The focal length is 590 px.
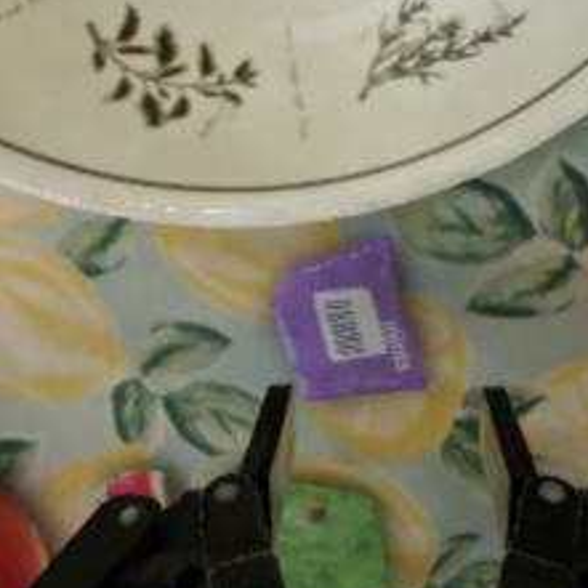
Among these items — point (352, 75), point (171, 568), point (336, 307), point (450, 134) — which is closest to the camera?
point (171, 568)

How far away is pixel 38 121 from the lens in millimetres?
180

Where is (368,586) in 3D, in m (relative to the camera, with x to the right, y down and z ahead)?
(0.037, 0.124, 0.299)

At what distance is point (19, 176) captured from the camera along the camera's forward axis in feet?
0.558

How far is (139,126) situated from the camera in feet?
0.607

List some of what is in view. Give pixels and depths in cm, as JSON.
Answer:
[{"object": "small purple packet", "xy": [349, 312], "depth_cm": 24.6}]

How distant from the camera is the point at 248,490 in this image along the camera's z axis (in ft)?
0.462

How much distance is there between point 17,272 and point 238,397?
10.4 cm

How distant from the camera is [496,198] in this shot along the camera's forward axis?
8.97 inches

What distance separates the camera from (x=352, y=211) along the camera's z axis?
16.3 cm

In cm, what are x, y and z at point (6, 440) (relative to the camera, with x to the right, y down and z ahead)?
(-12.0, 5.6, 29.8)

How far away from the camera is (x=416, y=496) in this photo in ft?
0.939

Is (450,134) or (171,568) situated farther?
(450,134)

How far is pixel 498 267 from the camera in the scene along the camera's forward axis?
23.9 centimetres

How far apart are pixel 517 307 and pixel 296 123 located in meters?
0.127

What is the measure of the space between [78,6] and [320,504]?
0.221 meters

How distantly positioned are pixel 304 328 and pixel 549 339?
0.103 metres

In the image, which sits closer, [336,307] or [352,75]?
[352,75]
